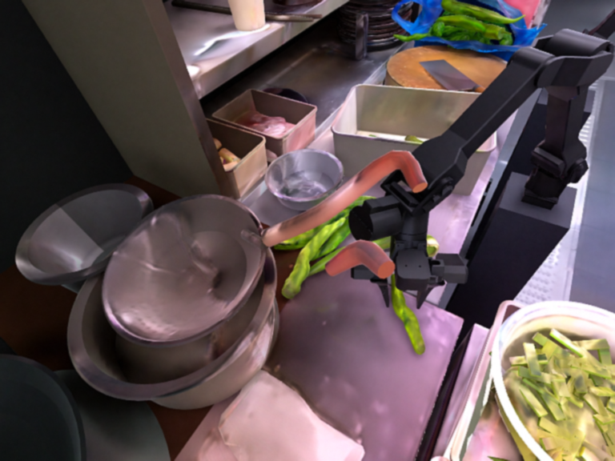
Prompt: How distant is the spot at pixel (588, 234) from the clear bowl at (284, 178), in metres? A rough figure will do.
Response: Approximately 1.69 meters

Prompt: Between the clear bowl at (284, 178) and the green pepper at (416, 341), which is nearer the lens?
Response: The green pepper

Prompt: Kindly provide the distance between the green pepper at (416, 341) and the round metal kitchenware at (198, 246). Give it in metres. A rough figure will do.
Response: Approximately 0.42 meters

